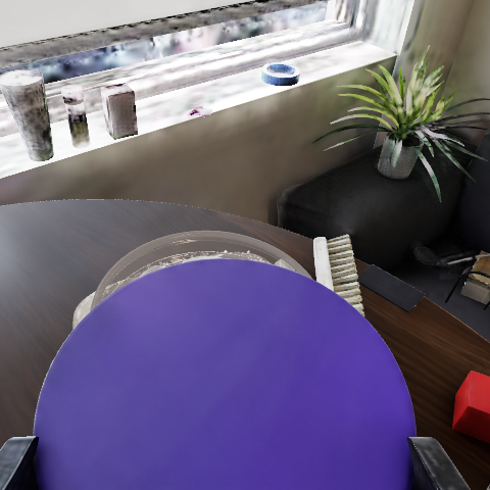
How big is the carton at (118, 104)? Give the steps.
Physical span ≈ 10.4 cm
Edge pixels: (116, 83), (123, 137)
Span in pixels = √((123 − 116)² + (137 − 83)²) = 54 px
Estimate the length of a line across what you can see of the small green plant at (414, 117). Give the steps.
Physical span ≈ 31.6 cm
Edge pixels: (387, 177), (437, 68)
Span in pixels = √((437 − 387)² + (177 − 68)²) = 120 px
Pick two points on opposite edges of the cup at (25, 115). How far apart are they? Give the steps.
Physical span ≈ 6.2 cm
Edge pixels: (14, 121), (47, 107)
Span in pixels = √((47 − 14)² + (121 − 107)²) = 36 px
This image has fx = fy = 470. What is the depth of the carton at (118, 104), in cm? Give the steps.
Depth = focal length × physical span ÷ span in pixels = 470 × 10.4 ÷ 54 = 90.5 cm
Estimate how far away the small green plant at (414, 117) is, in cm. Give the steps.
Depth = focal length × physical span ÷ span in pixels = 470 × 31.6 ÷ 120 = 123.8 cm
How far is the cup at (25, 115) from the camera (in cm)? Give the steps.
Depth = focal length × physical span ÷ span in pixels = 470 × 6.2 ÷ 36 = 80.9 cm
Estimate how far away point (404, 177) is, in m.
1.348
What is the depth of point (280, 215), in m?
1.324
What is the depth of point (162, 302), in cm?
13.6
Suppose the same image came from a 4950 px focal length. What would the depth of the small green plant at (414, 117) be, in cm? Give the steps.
Depth = focal length × physical span ÷ span in pixels = 4950 × 31.6 ÷ 120 = 1303.5 cm
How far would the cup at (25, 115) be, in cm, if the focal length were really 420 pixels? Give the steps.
Depth = focal length × physical span ÷ span in pixels = 420 × 6.2 ÷ 36 = 72.3 cm
